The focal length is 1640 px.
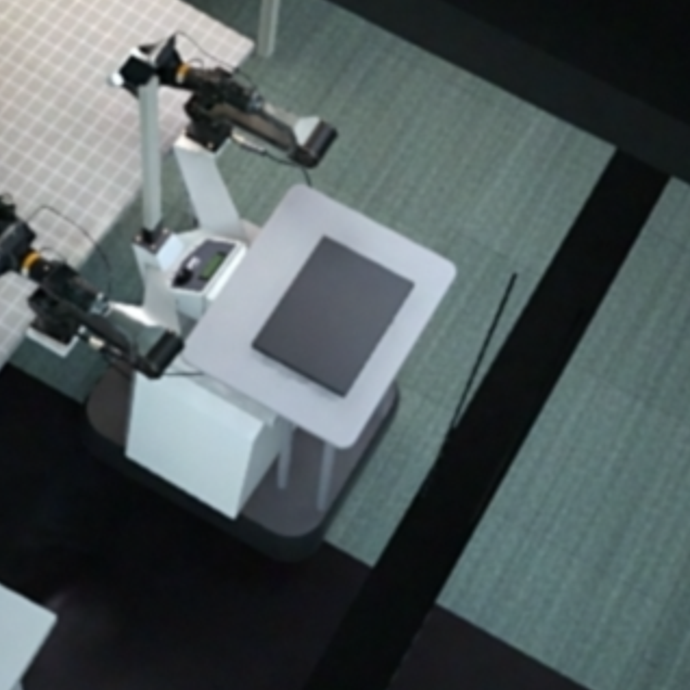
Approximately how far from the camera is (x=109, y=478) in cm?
416.7

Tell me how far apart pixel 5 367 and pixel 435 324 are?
1.162 m

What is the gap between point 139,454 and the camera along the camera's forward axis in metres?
3.963

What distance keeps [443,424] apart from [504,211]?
2.288 feet

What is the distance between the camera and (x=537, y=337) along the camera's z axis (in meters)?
1.746

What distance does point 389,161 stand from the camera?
470.5cm

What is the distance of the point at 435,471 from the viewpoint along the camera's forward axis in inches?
65.42

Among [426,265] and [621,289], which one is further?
[621,289]

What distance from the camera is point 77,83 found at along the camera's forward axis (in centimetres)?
380.5

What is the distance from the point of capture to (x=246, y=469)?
377.4 centimetres

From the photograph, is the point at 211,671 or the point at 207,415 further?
the point at 211,671

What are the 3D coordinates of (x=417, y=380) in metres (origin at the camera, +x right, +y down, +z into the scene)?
(0.195, 0.096, 4.397)

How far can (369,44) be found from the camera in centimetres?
488.5

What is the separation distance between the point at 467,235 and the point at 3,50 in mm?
1444

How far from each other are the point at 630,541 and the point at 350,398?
115.7 centimetres

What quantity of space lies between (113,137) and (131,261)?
2.487ft

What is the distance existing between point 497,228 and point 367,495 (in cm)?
90.7

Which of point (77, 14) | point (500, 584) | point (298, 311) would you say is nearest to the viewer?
point (298, 311)

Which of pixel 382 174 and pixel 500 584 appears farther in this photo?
pixel 382 174

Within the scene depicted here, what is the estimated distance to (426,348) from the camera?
444.5cm

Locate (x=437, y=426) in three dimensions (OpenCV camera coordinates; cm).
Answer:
(24.4, 21.6, 434.3)

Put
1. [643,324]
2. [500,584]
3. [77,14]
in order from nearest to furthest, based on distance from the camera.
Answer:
[77,14] < [500,584] < [643,324]

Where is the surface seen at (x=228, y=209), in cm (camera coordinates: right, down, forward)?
(-26.6, -31.1, 375.5)
